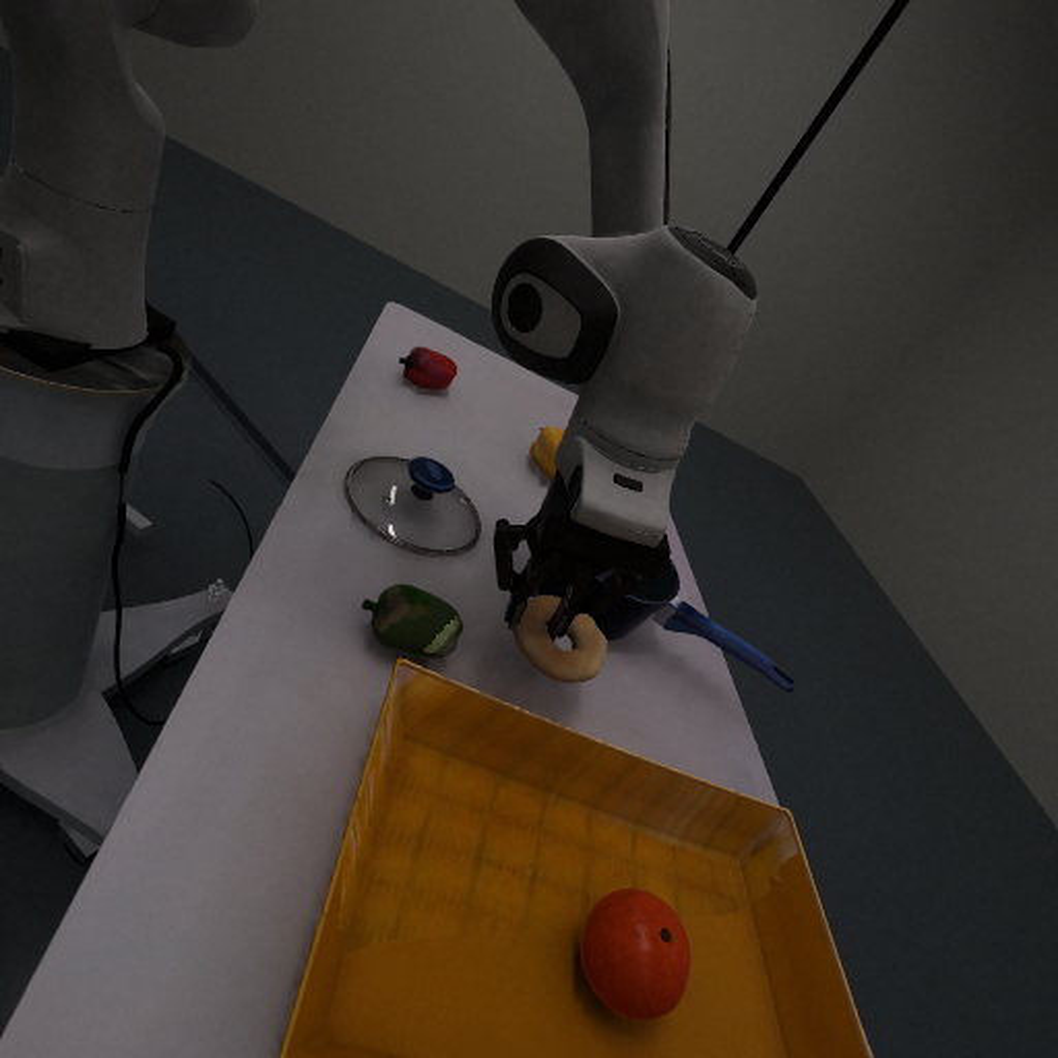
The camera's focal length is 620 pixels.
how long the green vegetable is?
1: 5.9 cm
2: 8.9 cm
2

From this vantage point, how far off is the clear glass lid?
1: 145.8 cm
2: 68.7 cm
2

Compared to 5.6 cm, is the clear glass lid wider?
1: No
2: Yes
2

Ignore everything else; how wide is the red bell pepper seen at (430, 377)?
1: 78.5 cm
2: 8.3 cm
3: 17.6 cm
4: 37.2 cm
2

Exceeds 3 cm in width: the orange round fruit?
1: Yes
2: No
1

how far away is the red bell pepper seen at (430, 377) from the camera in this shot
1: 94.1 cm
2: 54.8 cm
1

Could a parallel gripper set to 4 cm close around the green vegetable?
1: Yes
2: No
2

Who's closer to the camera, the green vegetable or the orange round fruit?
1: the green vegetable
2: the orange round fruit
2

